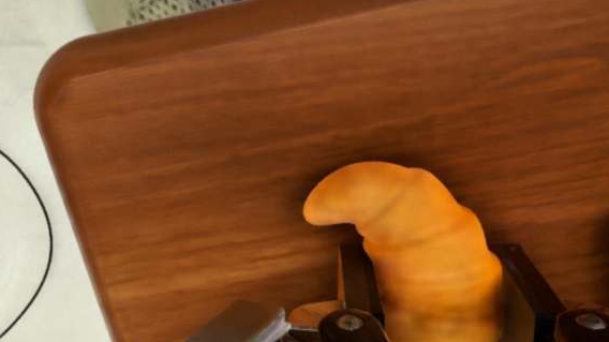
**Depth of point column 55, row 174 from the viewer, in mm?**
around 171 mm

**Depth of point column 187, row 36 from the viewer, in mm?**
around 159 mm

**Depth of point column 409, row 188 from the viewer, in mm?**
around 147 mm

